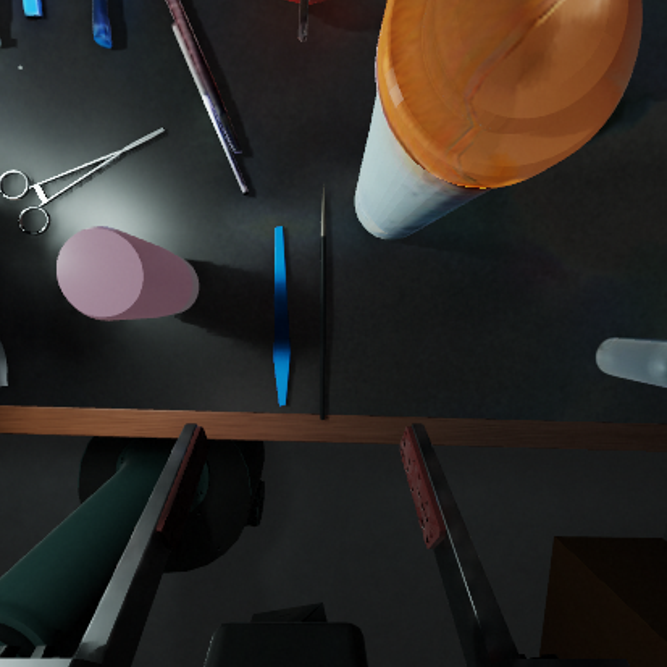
Centering the tool tip on the pink container at (x=120, y=259) calls for a sideways translation of 93 millimeters left.
The gripper's remaining advance to be level with the white container at (x=407, y=176) is 52 millimeters.
The straight-line distance between the gripper tips and the small clear dropper bottle at (x=659, y=360) is 233 millimeters.
Measured from the fingertips, the long blue strip at (x=285, y=349) is 100 millimeters away.
The horizontal offset in the image from the tool tip to the white container at (x=407, y=176) is 41 millimeters right.
